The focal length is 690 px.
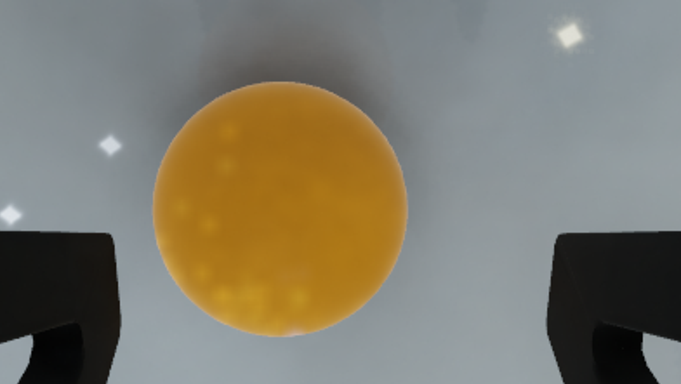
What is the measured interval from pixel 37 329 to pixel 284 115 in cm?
4.4

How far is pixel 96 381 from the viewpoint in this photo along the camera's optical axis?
0.268 feet

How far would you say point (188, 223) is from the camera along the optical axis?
0.094m

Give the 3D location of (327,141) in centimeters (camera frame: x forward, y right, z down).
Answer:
(9.5, -0.2, -0.7)

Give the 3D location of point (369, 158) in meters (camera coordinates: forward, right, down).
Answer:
(0.098, 0.004, -0.005)

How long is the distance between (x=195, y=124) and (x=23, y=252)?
0.042 metres

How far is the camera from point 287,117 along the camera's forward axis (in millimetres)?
96

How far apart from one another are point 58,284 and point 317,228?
0.034 meters

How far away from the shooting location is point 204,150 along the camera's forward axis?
0.313 ft

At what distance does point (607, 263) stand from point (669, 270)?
1.2 centimetres

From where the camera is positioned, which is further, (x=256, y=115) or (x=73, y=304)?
(x=256, y=115)

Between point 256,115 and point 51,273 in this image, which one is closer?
point 51,273

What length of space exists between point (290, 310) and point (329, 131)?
26 millimetres

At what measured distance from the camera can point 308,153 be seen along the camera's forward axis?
0.093 metres

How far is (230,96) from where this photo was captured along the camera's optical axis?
0.103 meters

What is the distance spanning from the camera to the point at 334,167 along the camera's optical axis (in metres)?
0.094

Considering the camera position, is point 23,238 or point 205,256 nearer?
point 23,238

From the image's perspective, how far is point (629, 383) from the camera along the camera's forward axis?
77mm

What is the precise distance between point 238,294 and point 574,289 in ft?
0.143

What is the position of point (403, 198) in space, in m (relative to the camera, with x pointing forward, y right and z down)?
(0.105, 0.010, 0.001)

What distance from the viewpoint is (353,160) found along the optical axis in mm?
96
